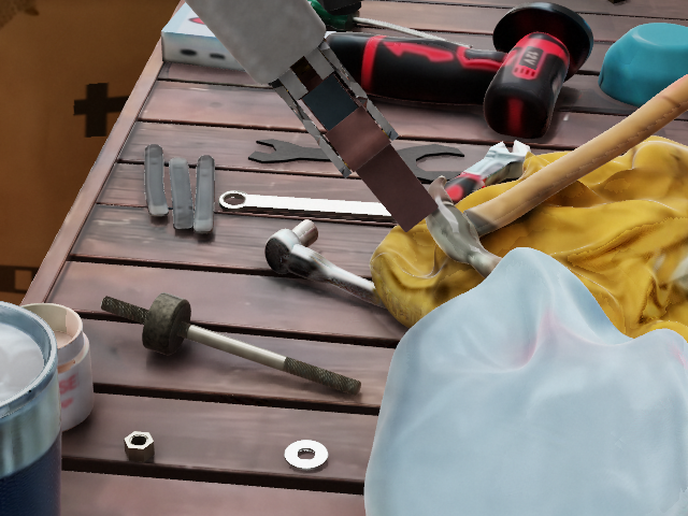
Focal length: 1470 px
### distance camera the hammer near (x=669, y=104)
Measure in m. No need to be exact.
It's 0.99 m away.

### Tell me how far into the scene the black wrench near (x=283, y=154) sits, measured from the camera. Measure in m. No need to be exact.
About 1.14 m.

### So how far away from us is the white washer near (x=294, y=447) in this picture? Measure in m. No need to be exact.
The camera is 0.84 m from the white washer near (x=294, y=447).

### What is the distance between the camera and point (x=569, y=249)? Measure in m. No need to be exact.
The depth is 0.93 m.

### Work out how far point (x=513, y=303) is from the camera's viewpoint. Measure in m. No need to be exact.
The depth is 0.71 m.

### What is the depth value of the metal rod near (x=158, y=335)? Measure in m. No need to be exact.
About 0.90 m.

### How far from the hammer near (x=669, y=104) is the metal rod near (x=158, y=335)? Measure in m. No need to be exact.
I get 0.38 m.

